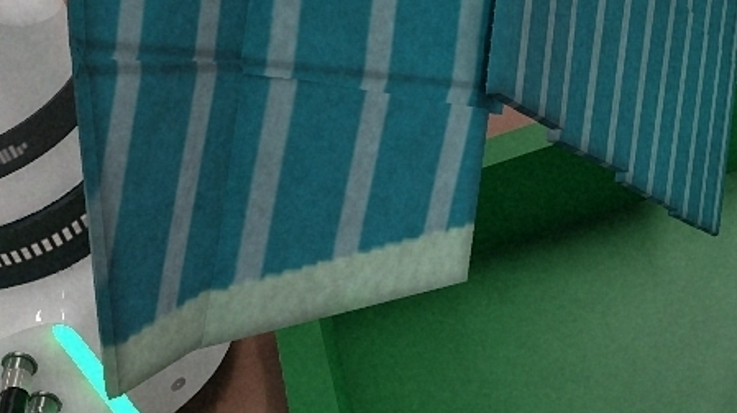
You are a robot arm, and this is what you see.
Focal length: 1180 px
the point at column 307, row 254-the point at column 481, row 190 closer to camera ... point at column 307, row 254
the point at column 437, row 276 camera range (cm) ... 30
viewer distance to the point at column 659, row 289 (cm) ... 61
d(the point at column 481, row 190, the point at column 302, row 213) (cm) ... 37
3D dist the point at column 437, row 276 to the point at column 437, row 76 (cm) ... 5
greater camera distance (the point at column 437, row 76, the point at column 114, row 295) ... point at column 437, row 76
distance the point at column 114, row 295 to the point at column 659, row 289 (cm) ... 43
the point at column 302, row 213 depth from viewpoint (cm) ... 27
